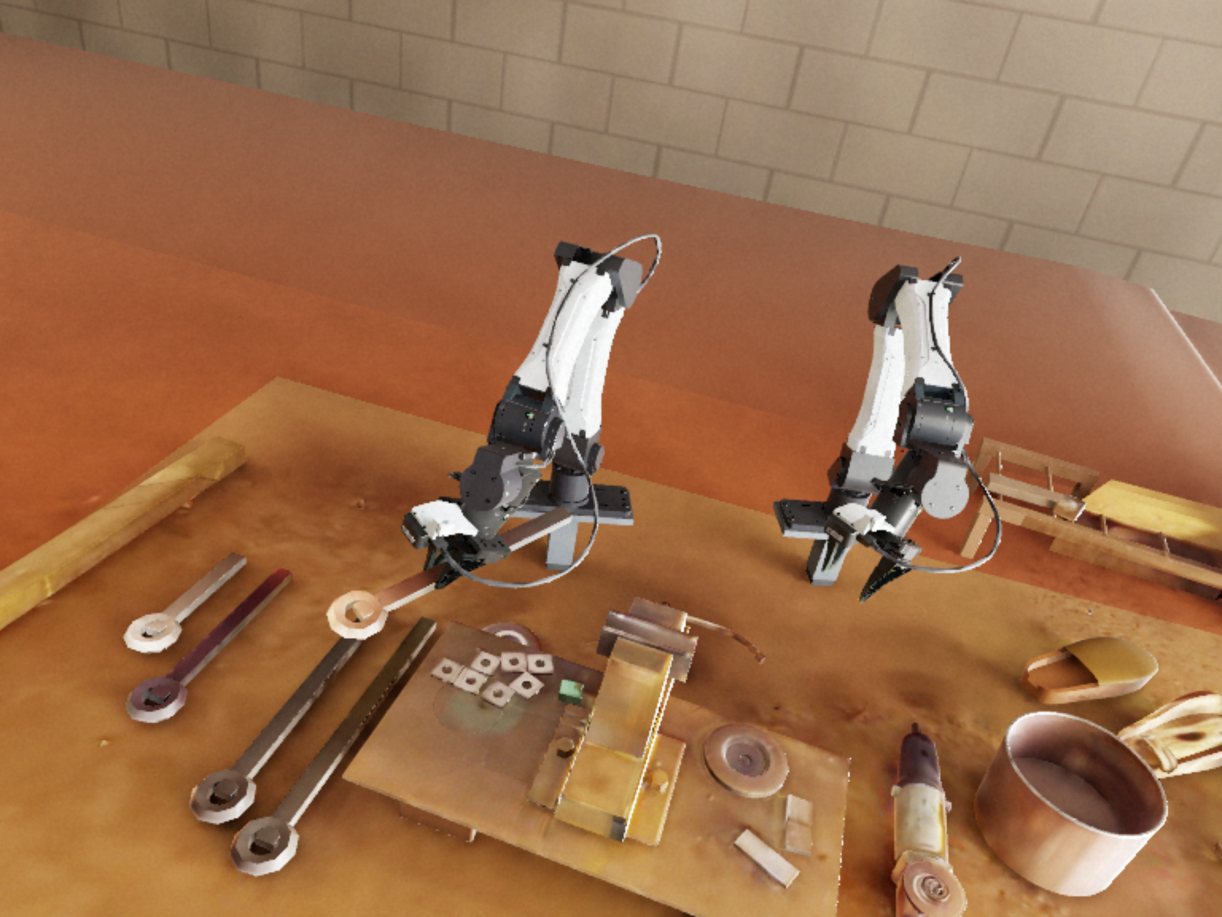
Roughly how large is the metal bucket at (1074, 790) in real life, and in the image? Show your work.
True size ≈ 22.2 cm
Edge pixels: (1005, 864), (1119, 737)
Size in pixels = √((1119 - 1005)² + (864 - 737)²) = 171 px
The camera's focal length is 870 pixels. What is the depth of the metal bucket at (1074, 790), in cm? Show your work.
Depth = focal length · true size / size in pixels = 870 · 22.2 / 171 = 112.9 cm
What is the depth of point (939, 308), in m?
1.195
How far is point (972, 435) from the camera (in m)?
2.033
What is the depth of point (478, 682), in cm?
107.8
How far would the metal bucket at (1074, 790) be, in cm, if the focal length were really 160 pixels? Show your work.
Depth = focal length · true size / size in pixels = 160 · 22.2 / 171 = 20.8 cm
